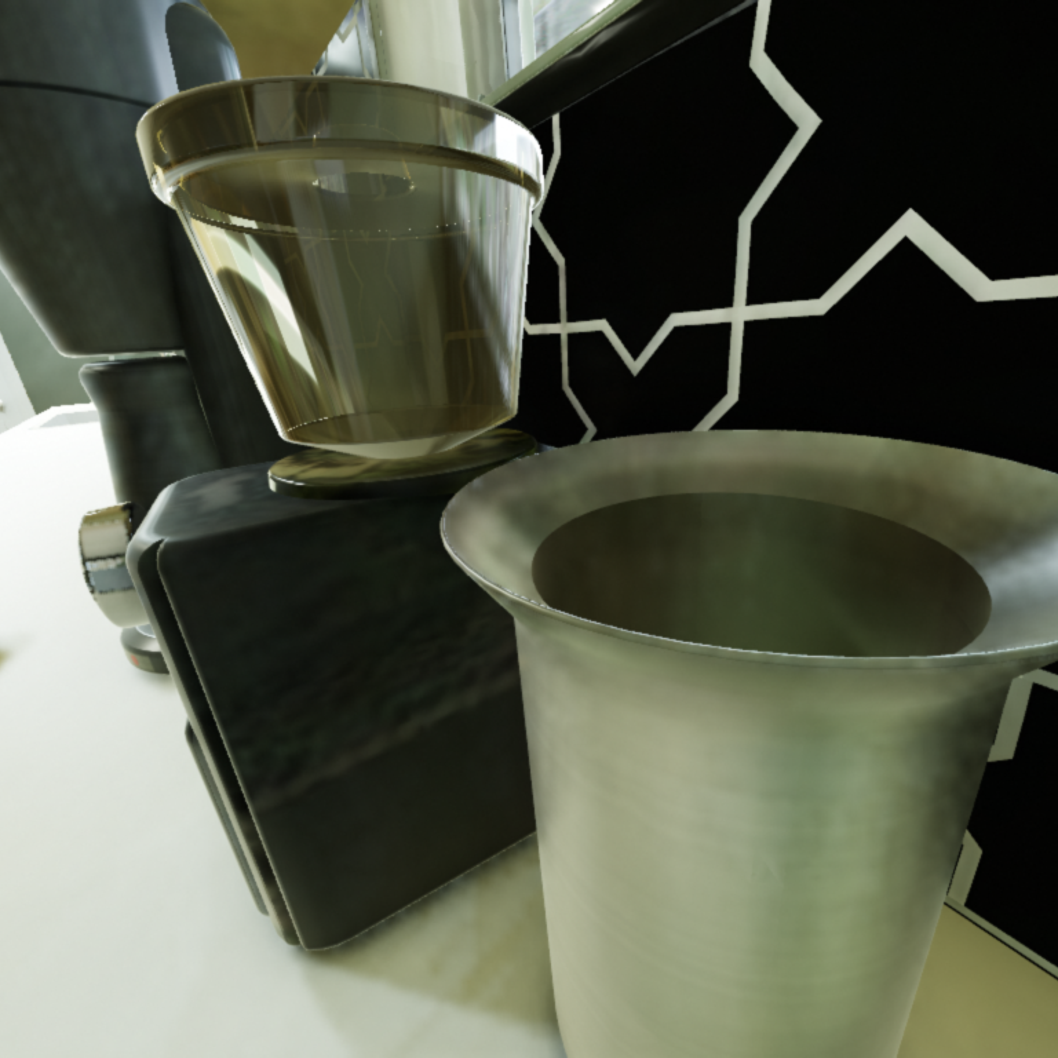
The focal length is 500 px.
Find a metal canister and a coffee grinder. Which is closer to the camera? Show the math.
Metal canister: at (774, 711), depth ≈ 6.8 cm
Coffee grinder: at (368, 748), depth ≈ 17.2 cm
Compare the depths: 6.8 < 17.2
Closer: metal canister
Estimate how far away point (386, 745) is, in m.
0.175
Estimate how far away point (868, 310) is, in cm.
16.1
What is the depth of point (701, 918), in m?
0.091
